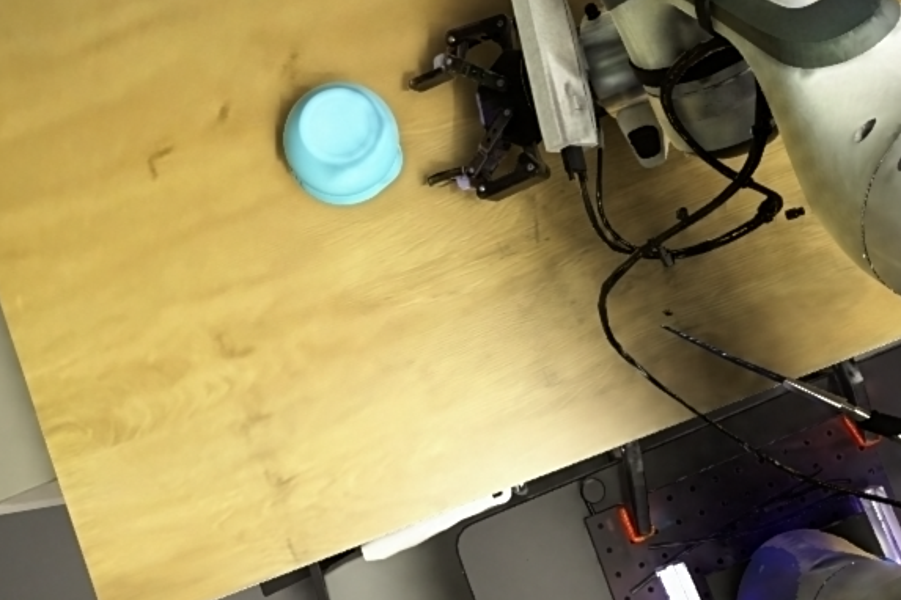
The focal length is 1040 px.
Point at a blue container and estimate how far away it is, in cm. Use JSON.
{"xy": [318, 135], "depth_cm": 86.4}
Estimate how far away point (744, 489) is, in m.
1.05
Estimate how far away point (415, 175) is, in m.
0.94
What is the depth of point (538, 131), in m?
0.85
